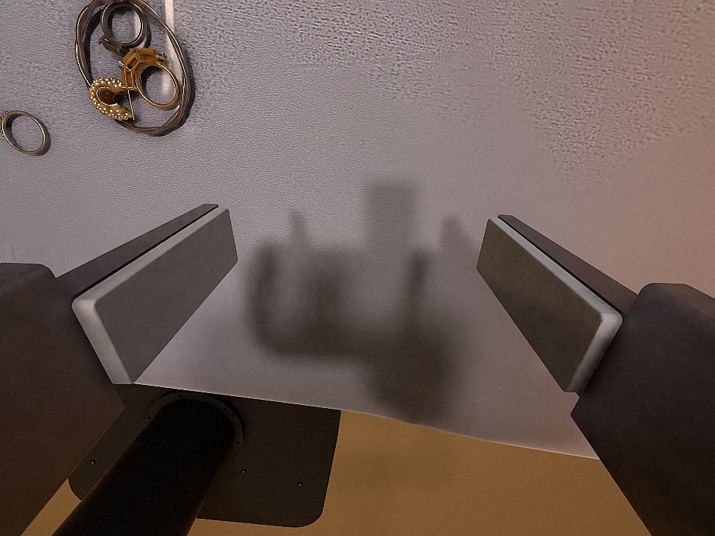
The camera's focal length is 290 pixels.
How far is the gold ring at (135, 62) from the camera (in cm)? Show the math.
Real size ≈ 2.3 cm
Opposite edges: (140, 95), (164, 53)
Size in pixels = sqrt((164 - 140)^2 + (95 - 53)^2) = 48 px
Distance = focal length * real size / size in pixels = 290 * 2.3 / 48 = 13.9 cm
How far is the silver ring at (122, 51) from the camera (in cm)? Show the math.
Real size ≈ 2.4 cm
Opposite edges: (106, 49), (135, 6)
Size in pixels = sqrt((135 - 106)^2 + (49 - 6)^2) = 52 px
Distance = focal length * real size / size in pixels = 290 * 2.4 / 52 = 13.4 cm
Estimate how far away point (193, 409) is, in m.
0.549
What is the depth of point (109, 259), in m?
0.053
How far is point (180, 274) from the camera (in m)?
0.063
